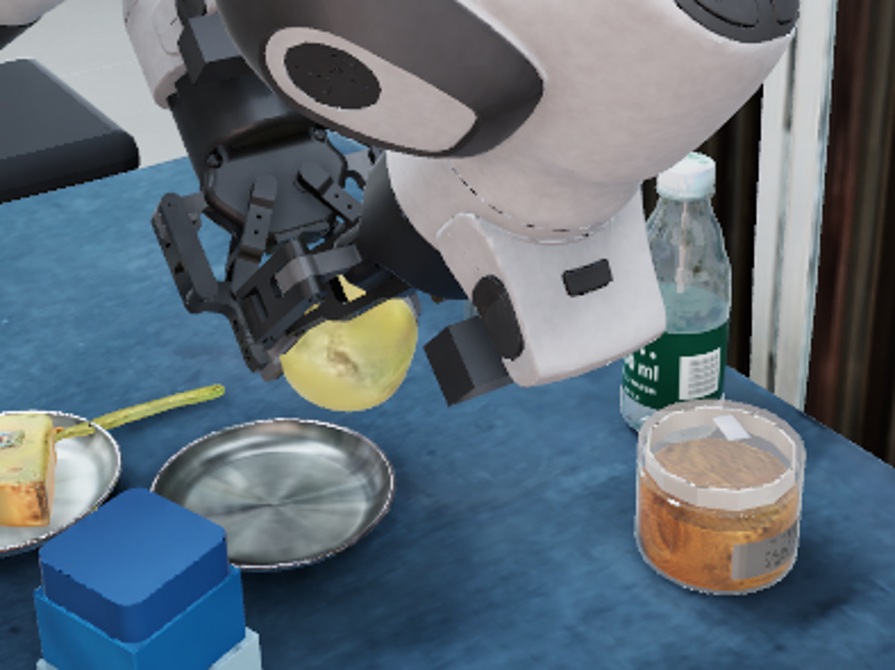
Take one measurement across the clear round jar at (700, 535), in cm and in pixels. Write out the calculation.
Real size ≈ 8.1 cm
Endpoints: (636, 529), (796, 545)
Size in pixels = √((796 − 636)² + (545 − 529)²) = 161 px
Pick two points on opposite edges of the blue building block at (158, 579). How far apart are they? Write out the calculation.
Real size ≈ 8.2 cm
Endpoints: (43, 579), (240, 579)
Size in pixels = 240 − 43 = 197 px
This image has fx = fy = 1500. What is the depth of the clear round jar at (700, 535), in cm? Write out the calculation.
Distance from the camera = focal length × real size ÷ size in pixels = 1500 × 8.1 ÷ 161 = 75.5 cm
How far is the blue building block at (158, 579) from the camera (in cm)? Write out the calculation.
Distance from the camera = focal length × real size ÷ size in pixels = 1500 × 8.2 ÷ 197 = 62.4 cm
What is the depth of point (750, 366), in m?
1.06
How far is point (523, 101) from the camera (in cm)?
46.7
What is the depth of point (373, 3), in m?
0.45
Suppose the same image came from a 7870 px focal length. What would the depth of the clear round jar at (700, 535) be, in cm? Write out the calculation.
Distance from the camera = focal length × real size ÷ size in pixels = 7870 × 8.1 ÷ 161 = 395.9 cm
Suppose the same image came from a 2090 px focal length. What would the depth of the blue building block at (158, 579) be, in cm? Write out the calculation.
Distance from the camera = focal length × real size ÷ size in pixels = 2090 × 8.2 ÷ 197 = 87.0 cm
